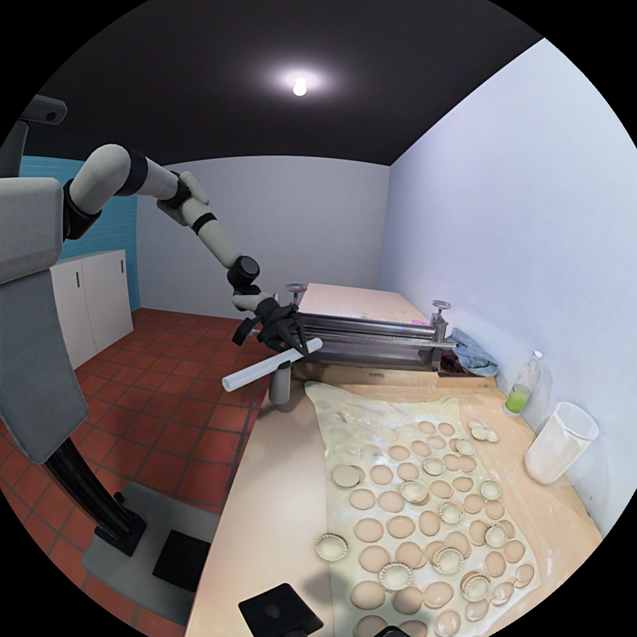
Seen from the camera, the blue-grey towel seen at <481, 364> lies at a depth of 656 mm.
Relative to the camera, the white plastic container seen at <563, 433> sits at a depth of 264 mm.
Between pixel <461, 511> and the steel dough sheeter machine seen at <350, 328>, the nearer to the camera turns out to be pixel <461, 511>.
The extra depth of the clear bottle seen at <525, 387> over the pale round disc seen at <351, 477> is 117 mm.
